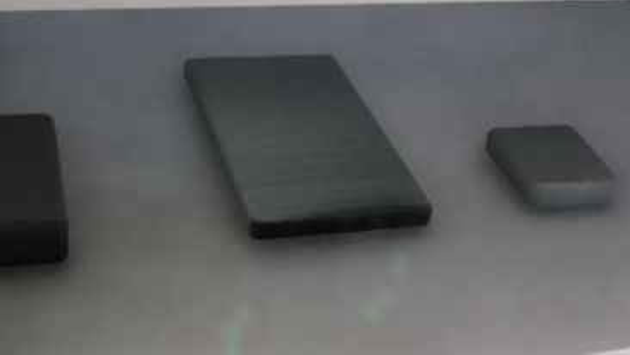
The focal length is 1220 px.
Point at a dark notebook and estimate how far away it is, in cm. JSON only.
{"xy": [314, 114], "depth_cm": 70.4}
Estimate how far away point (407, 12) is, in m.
0.905
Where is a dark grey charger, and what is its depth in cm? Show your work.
Pixel: (551, 161)
Opposite edges: (499, 169), (605, 162)
Apparent span = √((605 − 499)² + (169 − 162)²) = 106 px
Physical span ≈ 6.1 cm
Distance from the camera = focal length × physical span ÷ apparent span = 1220 × 6.1 ÷ 106 = 70.2 cm
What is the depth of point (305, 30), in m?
0.850
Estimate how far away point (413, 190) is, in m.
0.643
